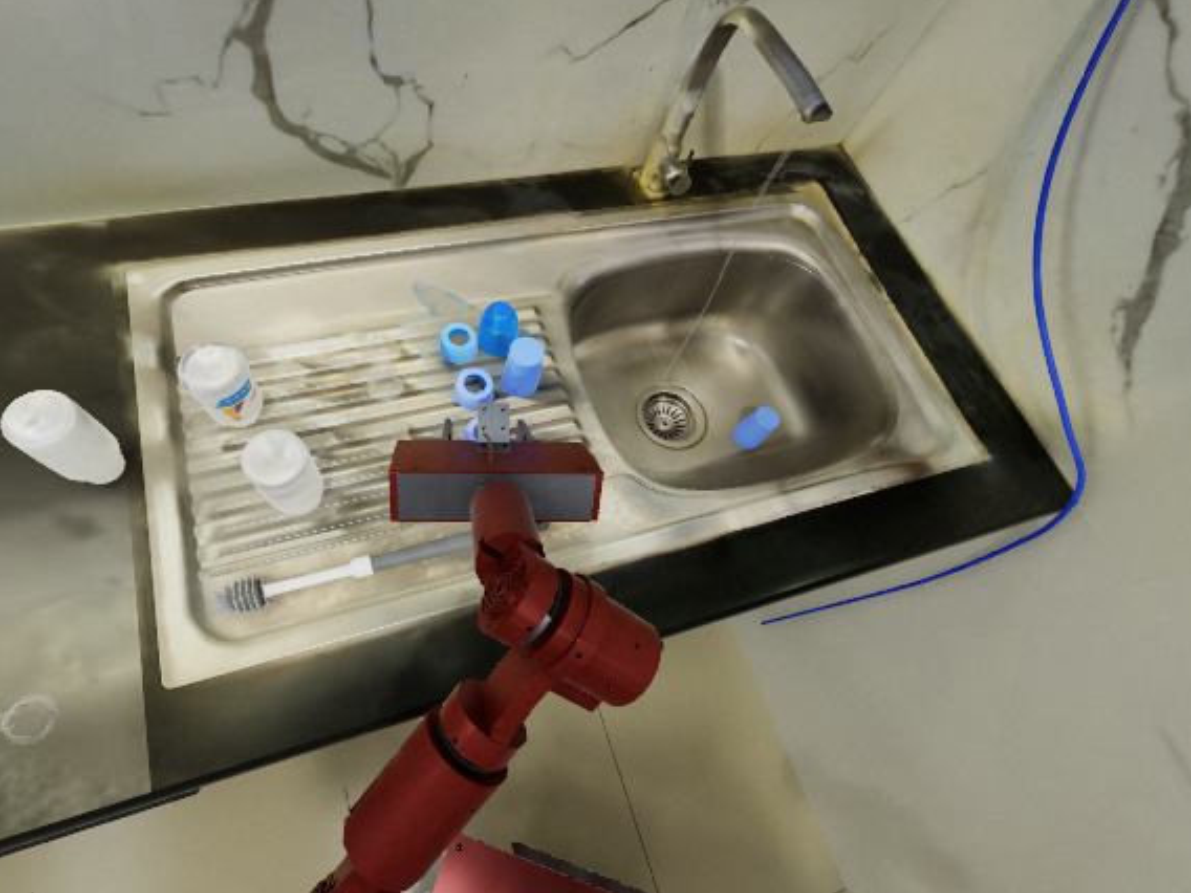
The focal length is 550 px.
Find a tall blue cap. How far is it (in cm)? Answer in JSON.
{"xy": [523, 357], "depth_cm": 57.4}
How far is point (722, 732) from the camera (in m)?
1.357
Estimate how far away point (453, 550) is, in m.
0.538
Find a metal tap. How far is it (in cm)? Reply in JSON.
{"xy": [806, 95], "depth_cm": 50.8}
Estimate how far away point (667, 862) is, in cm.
124.1
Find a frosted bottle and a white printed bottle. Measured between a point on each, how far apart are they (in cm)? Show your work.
Frosted bottle: pixel (49, 416), depth ≈ 44.2 cm
White printed bottle: pixel (227, 388), depth ≈ 49.0 cm
Offset in the image plane ≈ 12.1 cm
Depth offset = 49.0 - 44.2 = 4.8 cm
Distance = √(offset in the image plane² + depth offset²) = √(12.1² + 4.8²) = 13.0 cm
